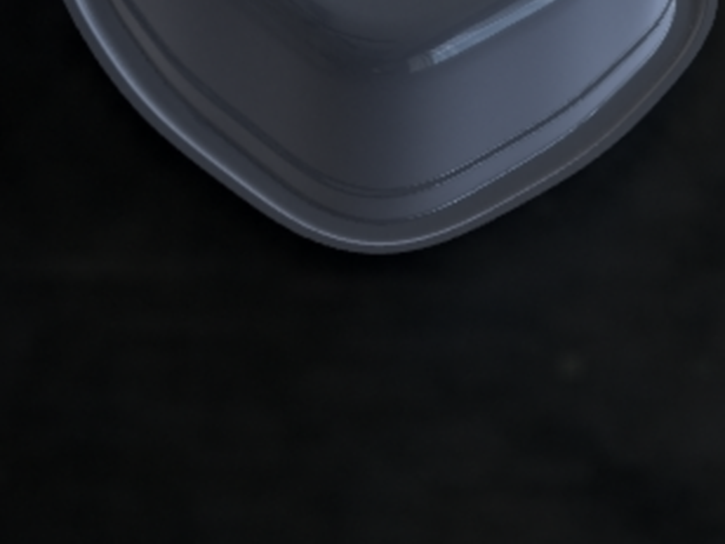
Would you say the point at (210,502) sits under 54 centimeters away from the camera? (yes/no) Answer: Yes.
Measure the point at (592,283) to the point at (210,502), straight line. Report lengths in cm. A rough figure will do. Answer: 11 centimeters.
how far is it the point at (556,356) to the point at (262,495)
Report lengths in cm. A rough figure will do. Answer: 8 centimeters.
What's the spatial distance between the point at (636,267) and the point at (62,345), in cm? A rough figure will do. Answer: 15 centimeters.
Tell me if the point at (62,345) is nearer to the camera than 74 centimeters. (yes/no) Answer: Yes.
